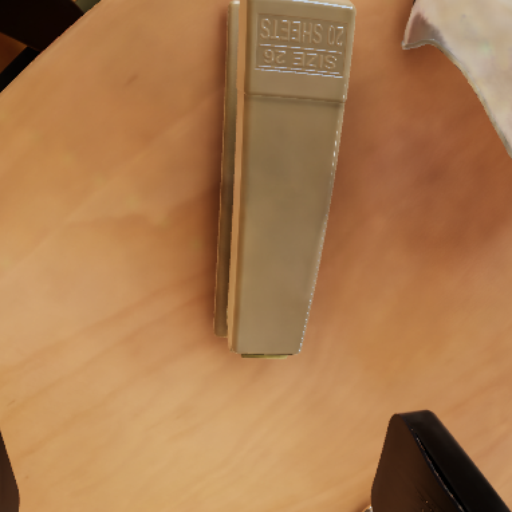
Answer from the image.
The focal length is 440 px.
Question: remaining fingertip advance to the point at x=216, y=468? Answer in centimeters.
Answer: Something like 12 centimeters.

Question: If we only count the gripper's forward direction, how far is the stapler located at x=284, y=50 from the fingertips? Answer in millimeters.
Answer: 63 millimeters along the approach axis.

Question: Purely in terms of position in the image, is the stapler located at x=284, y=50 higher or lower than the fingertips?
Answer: In the image, the stapler located at x=284, y=50 appears higher than the fingertips.

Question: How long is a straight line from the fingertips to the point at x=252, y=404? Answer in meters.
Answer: Distance is 0.14 meters.

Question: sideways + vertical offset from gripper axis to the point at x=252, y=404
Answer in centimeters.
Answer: You'd move 3 centimeters to the right and 7 centimeters down.

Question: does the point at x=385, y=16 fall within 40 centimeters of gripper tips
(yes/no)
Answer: Yes.

